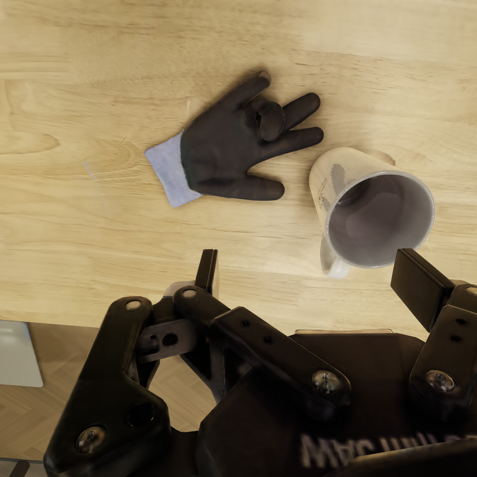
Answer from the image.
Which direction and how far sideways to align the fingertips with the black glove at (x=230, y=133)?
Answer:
0.042 metres left
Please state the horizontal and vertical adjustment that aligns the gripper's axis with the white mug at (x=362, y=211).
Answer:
0.098 metres right, 0.034 metres down
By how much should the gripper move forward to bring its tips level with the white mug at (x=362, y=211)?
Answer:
0.178 metres
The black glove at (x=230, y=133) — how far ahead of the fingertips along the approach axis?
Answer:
0.198 metres
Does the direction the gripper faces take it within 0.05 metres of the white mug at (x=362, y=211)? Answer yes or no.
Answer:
No
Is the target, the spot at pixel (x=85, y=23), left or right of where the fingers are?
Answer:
Left
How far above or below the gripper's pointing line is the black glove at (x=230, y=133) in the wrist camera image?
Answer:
0.043 metres up
